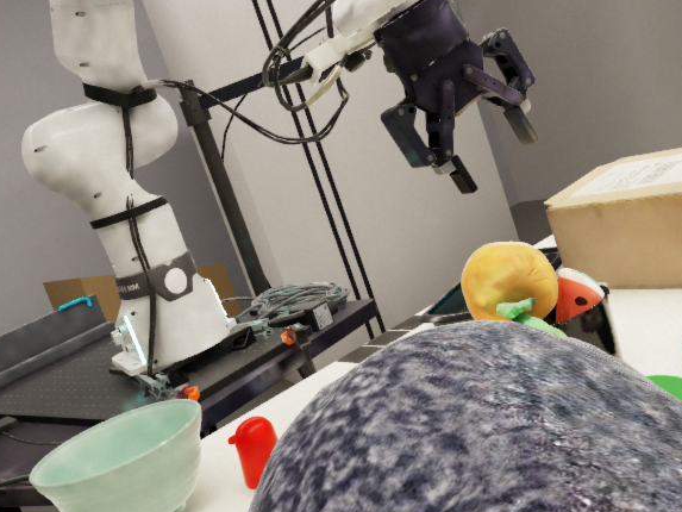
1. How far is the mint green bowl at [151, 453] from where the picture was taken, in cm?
77 centimetres.
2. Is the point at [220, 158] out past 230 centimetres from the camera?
Nope.
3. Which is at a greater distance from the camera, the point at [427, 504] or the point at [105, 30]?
The point at [105, 30].
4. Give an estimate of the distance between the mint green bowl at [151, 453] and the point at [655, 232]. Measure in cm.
58 centimetres.
